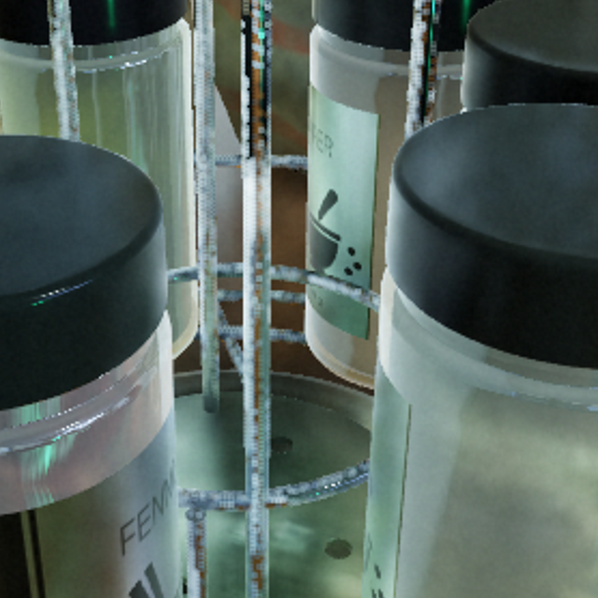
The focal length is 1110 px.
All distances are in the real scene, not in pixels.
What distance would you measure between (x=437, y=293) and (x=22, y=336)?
4.5 cm

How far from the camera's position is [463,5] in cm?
19.5

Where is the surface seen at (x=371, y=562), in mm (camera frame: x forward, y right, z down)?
(155, 9, 35)

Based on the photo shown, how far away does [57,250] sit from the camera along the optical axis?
0.365 feet

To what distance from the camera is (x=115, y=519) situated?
12.4cm

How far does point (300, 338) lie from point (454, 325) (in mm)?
142

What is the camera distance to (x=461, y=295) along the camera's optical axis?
120 millimetres

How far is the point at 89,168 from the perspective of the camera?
0.128 m

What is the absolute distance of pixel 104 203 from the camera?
0.395 ft

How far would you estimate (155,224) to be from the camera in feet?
0.385

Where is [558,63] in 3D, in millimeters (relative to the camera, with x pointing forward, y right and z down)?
(159, 36, -33)

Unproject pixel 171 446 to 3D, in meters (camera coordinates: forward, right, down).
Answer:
(0.133, -0.015, 0.017)

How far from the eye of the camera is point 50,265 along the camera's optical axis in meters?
0.108

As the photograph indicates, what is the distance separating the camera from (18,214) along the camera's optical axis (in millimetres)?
118
